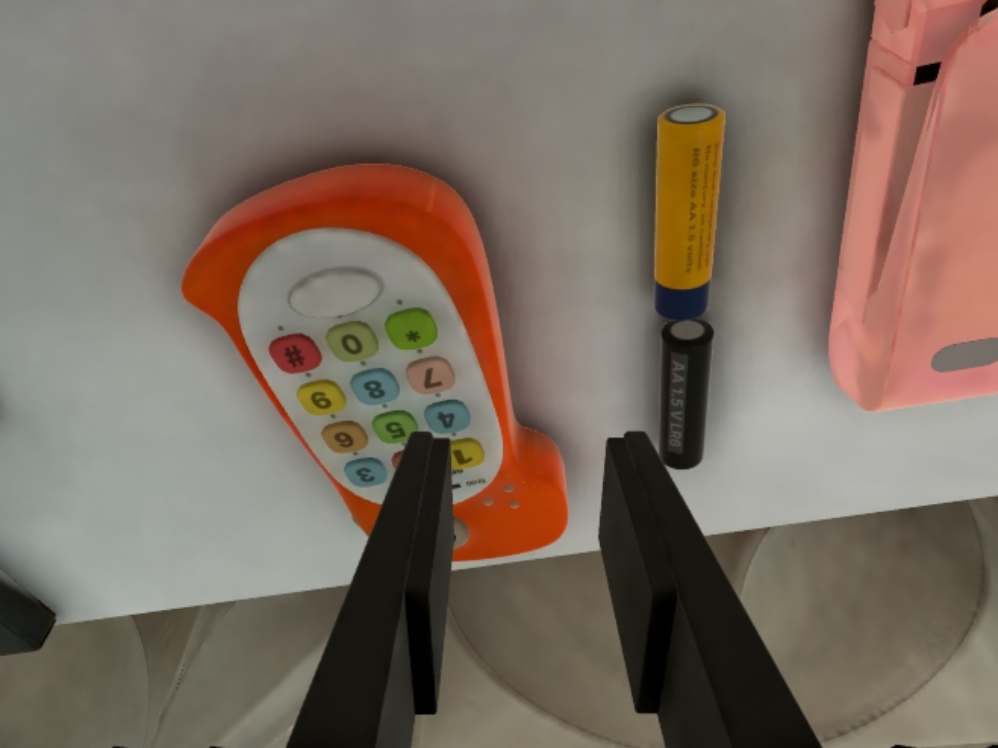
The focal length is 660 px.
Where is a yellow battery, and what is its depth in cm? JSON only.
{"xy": [674, 292], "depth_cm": 16.6}
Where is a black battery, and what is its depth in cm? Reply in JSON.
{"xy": [689, 377], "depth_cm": 18.3}
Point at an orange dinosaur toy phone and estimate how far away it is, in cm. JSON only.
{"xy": [332, 296], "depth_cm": 15.2}
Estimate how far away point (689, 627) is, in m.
0.08
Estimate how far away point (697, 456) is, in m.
0.21
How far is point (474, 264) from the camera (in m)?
0.15
